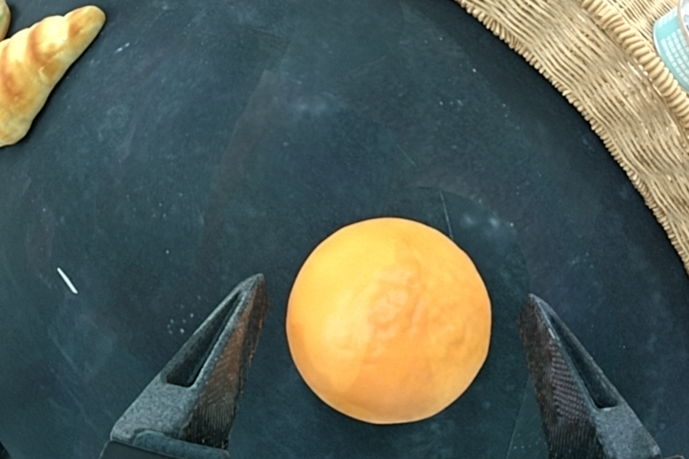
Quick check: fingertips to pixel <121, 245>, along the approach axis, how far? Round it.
4 cm
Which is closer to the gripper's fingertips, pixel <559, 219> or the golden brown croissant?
pixel <559, 219>
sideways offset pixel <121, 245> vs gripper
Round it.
14 cm left
